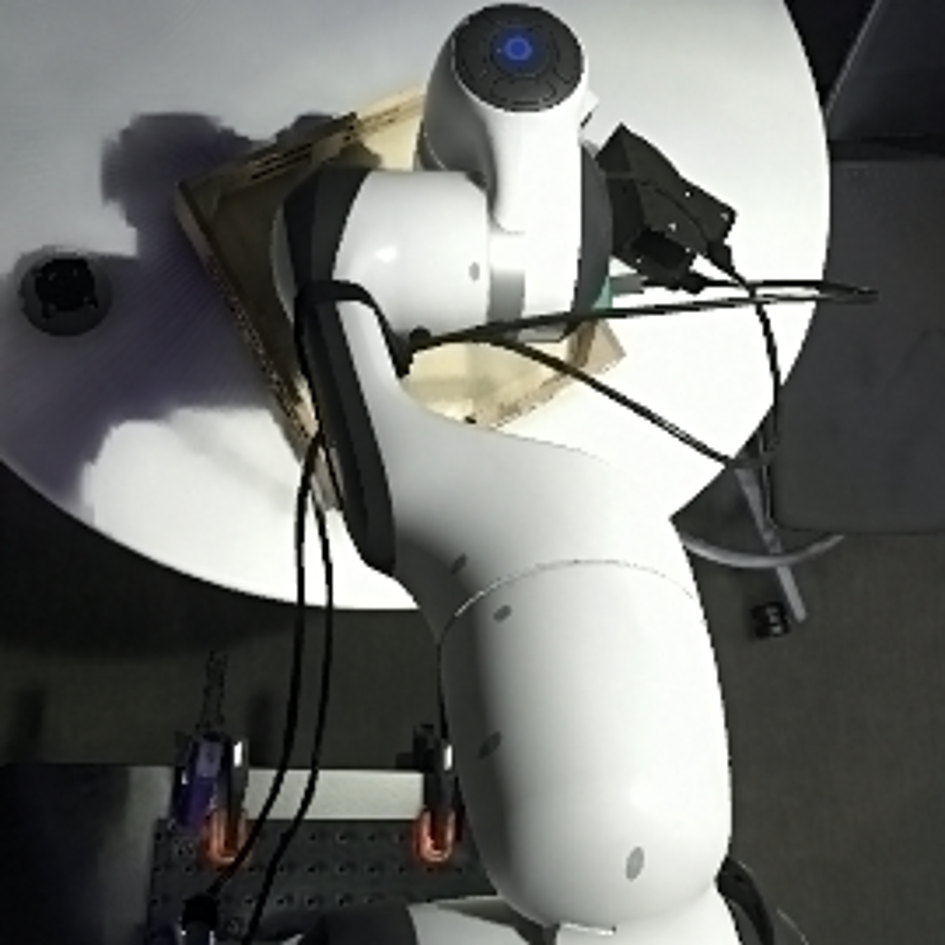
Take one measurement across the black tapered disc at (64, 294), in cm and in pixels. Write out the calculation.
Actual size ≈ 7.3 cm
Edges: (18, 294), (111, 294)
Apparent size = 111 − 18 = 93 px
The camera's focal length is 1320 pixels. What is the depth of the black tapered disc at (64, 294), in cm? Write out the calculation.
Distance from the camera = focal length × actual size ÷ apparent size = 1320 × 7.3 ÷ 93 = 103.6 cm
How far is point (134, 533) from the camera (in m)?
1.049
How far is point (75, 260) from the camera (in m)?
1.080
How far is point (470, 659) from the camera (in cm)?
50.0
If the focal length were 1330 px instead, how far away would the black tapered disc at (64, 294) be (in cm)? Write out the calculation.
Distance from the camera = focal length × actual size ÷ apparent size = 1330 × 7.3 ÷ 93 = 104.4 cm
